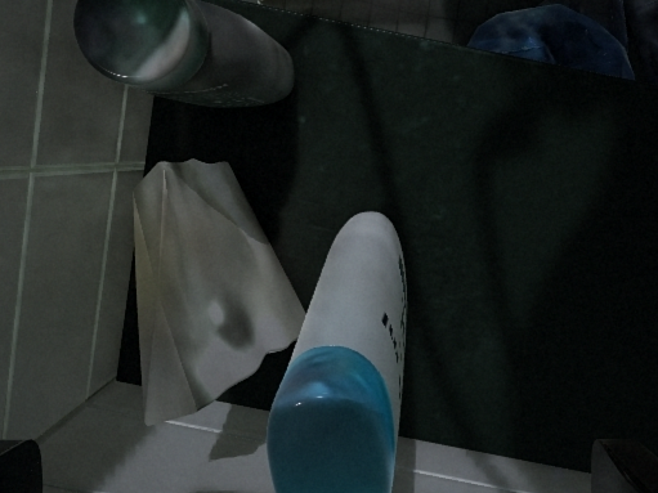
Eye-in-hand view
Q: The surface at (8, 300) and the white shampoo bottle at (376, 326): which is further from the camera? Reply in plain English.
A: Of the surface at (8, 300) and the white shampoo bottle at (376, 326), the camera is farther from the surface at (8, 300).
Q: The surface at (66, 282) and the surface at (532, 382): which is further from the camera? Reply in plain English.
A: Of the surface at (66, 282) and the surface at (532, 382), the camera is farther from the surface at (532, 382).
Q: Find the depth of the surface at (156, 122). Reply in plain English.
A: The camera sees the surface at (156, 122) at a depth of 14.3 inches.
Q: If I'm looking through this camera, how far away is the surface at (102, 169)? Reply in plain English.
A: The z-distance from the camera to the surface at (102, 169) is 12.6 inches.
